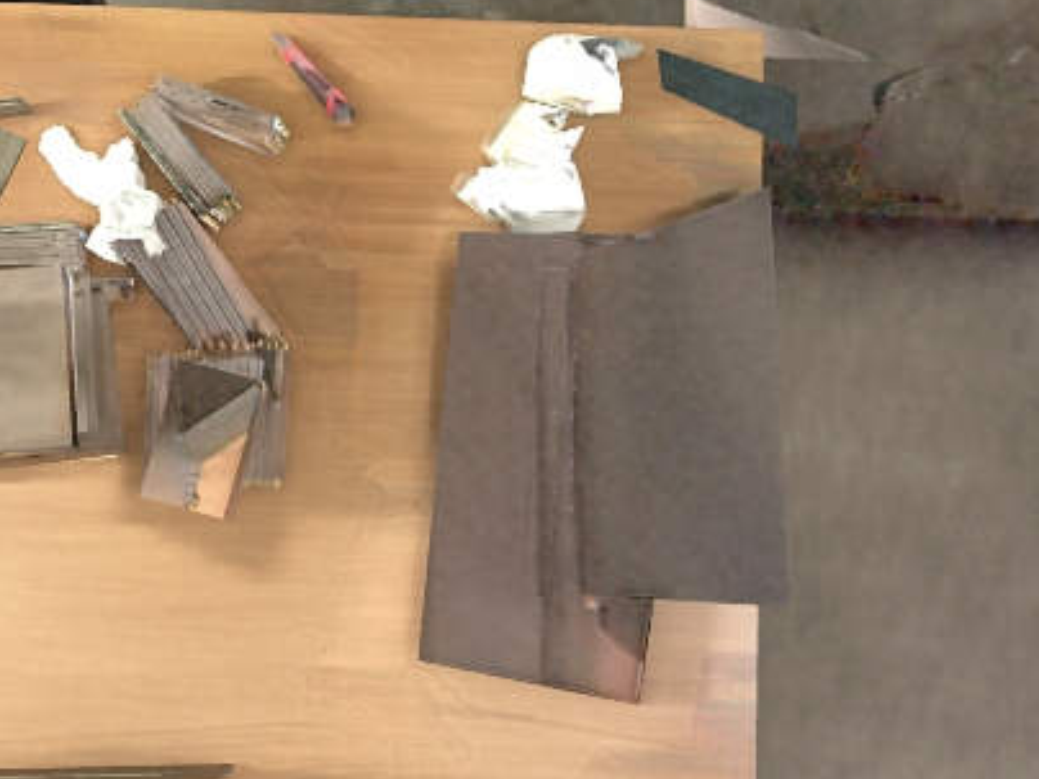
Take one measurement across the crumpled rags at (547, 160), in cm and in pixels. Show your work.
Real size: about 16.8 cm
Edge pixels: (504, 220), (571, 128)
Size in pixels = sqrt((571 - 504)^2 + (220 - 128)^2) = 114 px
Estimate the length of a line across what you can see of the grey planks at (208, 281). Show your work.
Real size: about 12.0 cm
Edge pixels: (167, 313), (231, 264)
Size in pixels = sqrt((231 - 167)^2 + (313 - 264)^2) = 81 px
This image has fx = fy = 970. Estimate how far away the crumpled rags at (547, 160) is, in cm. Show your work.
Depth = focal length * real size / size in pixels = 970 * 16.8 / 114 = 142.9 cm
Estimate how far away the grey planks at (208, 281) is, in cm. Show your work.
Depth = focal length * real size / size in pixels = 970 * 12.0 / 81 = 143.7 cm
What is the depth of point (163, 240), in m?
1.442
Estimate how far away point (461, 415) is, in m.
1.461
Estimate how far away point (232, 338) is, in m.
1.468
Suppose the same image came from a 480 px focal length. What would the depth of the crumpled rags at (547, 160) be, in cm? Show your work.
Depth = focal length * real size / size in pixels = 480 * 16.8 / 114 = 70.7 cm
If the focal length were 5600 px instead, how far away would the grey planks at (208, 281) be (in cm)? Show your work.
Depth = focal length * real size / size in pixels = 5600 * 12.0 / 81 = 829.6 cm
